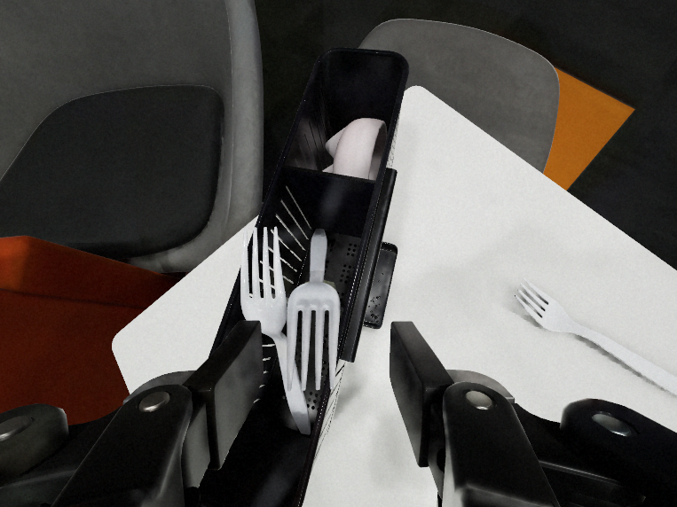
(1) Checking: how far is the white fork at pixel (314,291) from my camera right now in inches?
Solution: Approximately 5.4 inches
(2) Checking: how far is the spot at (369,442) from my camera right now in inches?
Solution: Approximately 8.4 inches
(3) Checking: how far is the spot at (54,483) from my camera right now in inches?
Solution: Approximately 1.6 inches
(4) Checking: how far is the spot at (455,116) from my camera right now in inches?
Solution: Approximately 11.4 inches
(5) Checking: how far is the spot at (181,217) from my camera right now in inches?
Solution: Approximately 21.0 inches
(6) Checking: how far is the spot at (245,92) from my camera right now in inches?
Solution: Approximately 18.9 inches
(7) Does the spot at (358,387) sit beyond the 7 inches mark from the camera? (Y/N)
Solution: Y
